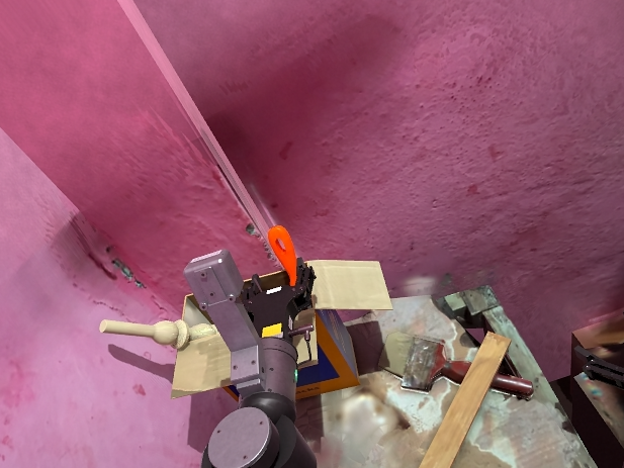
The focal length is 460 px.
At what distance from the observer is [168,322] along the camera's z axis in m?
0.66

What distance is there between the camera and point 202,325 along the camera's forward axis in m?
0.70

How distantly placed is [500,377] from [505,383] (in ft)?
0.04

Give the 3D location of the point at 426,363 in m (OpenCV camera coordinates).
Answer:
(0.189, 0.216, 0.756)

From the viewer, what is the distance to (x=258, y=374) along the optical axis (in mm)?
427

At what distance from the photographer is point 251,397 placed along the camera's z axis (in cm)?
43.1

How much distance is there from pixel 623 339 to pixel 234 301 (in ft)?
3.37

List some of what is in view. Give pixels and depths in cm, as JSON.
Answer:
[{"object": "red handled paint brush", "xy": [423, 360], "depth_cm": 76.2}, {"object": "cream turned wooden spindle", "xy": [166, 329], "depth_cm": 64.5}]

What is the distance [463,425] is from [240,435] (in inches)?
16.07

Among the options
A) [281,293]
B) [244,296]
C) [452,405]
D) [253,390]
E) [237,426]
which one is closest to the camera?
[237,426]

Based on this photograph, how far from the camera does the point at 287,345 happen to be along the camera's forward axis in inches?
19.46

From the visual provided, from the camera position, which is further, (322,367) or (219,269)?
(322,367)

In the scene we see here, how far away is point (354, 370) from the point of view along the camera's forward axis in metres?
0.78

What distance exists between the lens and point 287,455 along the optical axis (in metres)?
0.39

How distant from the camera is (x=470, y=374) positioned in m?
0.71

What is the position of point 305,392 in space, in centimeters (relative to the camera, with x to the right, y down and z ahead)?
(-1.1, 27.9, 79.4)

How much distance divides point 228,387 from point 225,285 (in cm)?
41.6

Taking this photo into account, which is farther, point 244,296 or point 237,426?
point 244,296
